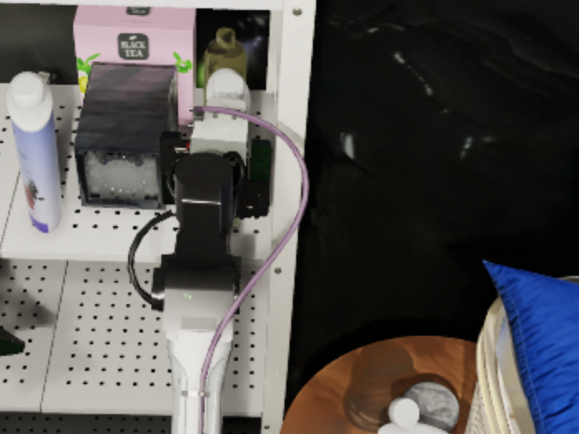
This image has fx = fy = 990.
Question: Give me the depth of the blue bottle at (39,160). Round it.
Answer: I'd say 1.16 m.

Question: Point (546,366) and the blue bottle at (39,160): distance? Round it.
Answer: Close to 0.67 m.

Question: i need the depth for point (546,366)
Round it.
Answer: 1.24 m or so.

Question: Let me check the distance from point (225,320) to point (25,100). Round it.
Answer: Close to 0.39 m.

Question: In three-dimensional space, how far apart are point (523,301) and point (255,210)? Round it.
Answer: 0.41 m

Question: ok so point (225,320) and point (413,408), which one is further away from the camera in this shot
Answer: It's point (413,408).

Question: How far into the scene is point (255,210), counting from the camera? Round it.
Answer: About 1.12 m from the camera.

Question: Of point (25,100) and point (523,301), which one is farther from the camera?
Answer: It would be point (523,301).

